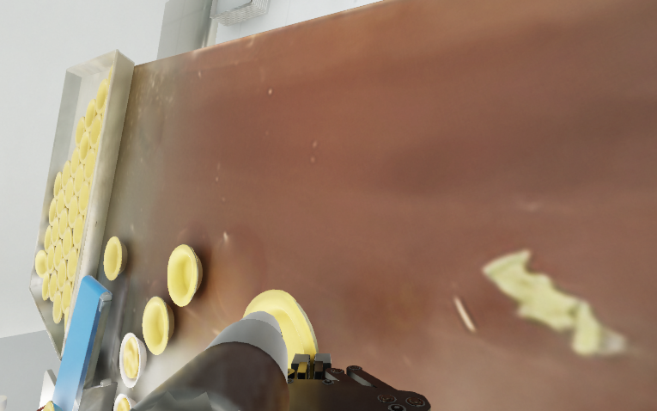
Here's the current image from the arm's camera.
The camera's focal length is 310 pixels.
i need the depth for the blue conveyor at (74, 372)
50.6 cm
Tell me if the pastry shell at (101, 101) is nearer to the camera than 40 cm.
nope
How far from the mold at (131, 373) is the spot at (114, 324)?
13.3 cm
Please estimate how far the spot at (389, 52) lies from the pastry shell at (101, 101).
70.5 cm
